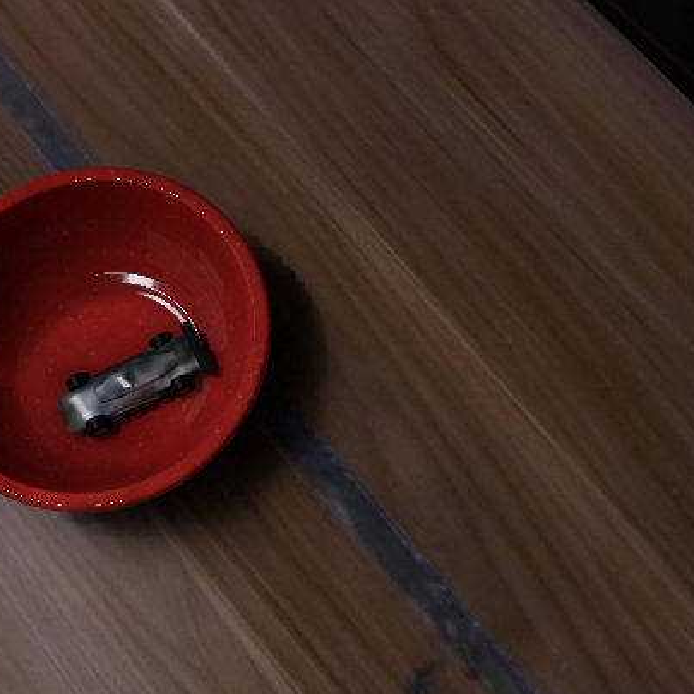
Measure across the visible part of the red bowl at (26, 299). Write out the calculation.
True span: about 16.4 cm
Edge pixels: (91, 166), (91, 511)
Span in the image = 511 - 166 = 345 px
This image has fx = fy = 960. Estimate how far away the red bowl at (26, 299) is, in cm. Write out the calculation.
Depth = focal length * true span / span in the image = 960 * 16.4 / 345 = 45.6 cm
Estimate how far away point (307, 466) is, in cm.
46.8
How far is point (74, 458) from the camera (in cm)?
47.2
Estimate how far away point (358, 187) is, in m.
0.497
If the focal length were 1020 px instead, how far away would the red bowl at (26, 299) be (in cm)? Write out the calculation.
Depth = focal length * true span / span in the image = 1020 * 16.4 / 345 = 48.5 cm
